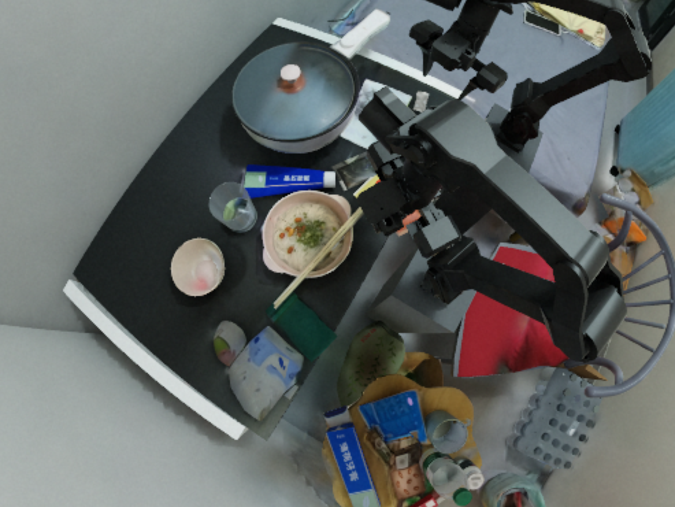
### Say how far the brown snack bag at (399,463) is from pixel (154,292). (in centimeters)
~63.6 cm

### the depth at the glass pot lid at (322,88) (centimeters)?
~61.0 cm

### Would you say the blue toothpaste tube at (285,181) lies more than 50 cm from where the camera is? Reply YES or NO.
YES

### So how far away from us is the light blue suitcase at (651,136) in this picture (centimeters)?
~115.0 cm

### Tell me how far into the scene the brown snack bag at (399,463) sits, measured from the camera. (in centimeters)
~70.4 cm

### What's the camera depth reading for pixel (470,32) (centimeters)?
~47.4 cm

